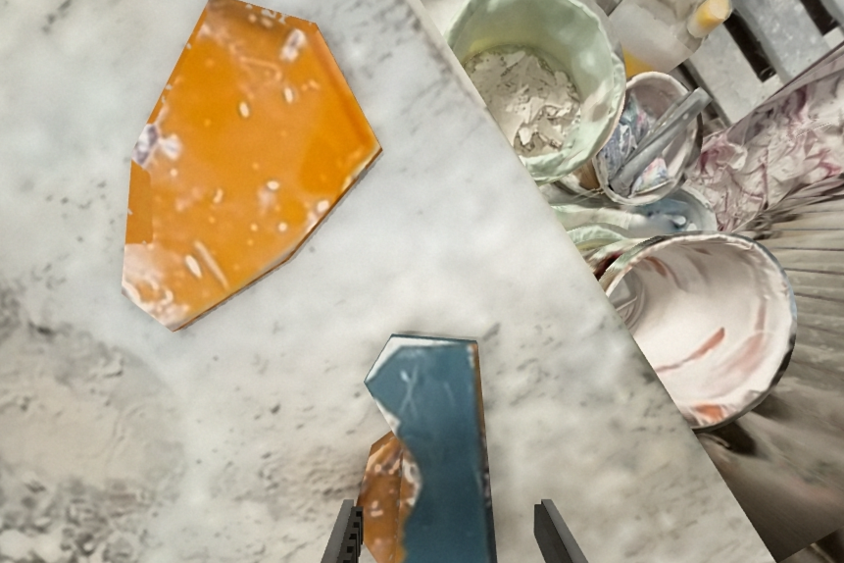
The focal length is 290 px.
**What's the along-axis gap between the gripper tips and point column 450, row 383?**
0.8 inches.

**What's the forward offset of point column 259, row 184 from the fingertips along the tool axis?**
1.0 inches.

**How does the arm need to move the fingertips, in the gripper frame, to reach point column 173, row 268?**
Left 4.6 inches, up 3.4 inches, forward 1.1 inches.

